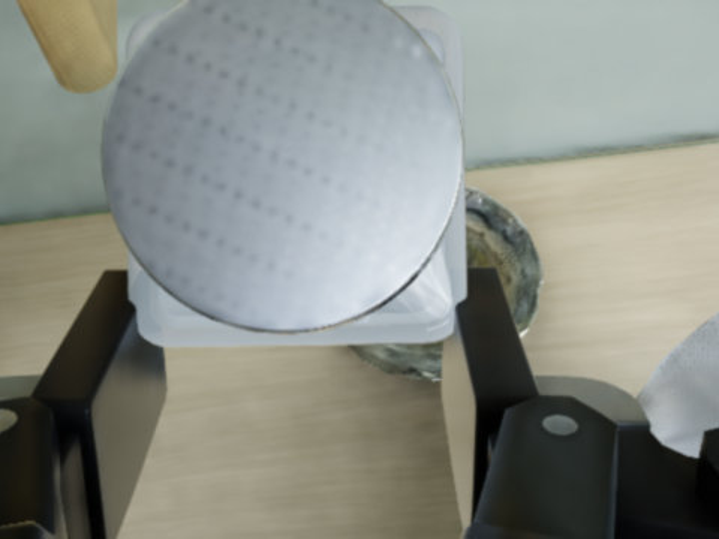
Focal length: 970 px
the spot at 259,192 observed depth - 4.1 inches.
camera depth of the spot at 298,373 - 16.0 inches.
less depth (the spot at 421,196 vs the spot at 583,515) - The spot at 583,515.
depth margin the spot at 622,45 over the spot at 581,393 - 11.3 inches.
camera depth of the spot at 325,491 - 15.0 inches.
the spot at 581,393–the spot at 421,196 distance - 1.1 inches.
